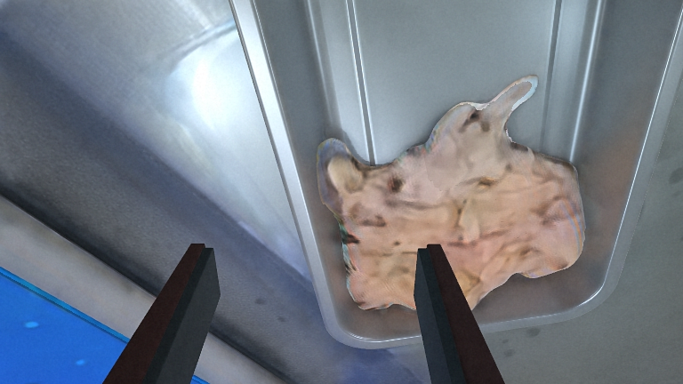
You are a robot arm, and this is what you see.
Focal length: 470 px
distance from fingertips to point (271, 318): 271 mm
point (57, 277) distance to camera: 298 mm
point (255, 60) lateral offset from jaws: 31 mm left
end effector lateral offset to point (57, 277): 171 mm left
TCP vertical move in camera frame for point (57, 277): down
point (255, 60) vert. offset from the gripper axis, wrist cam: 46 mm up
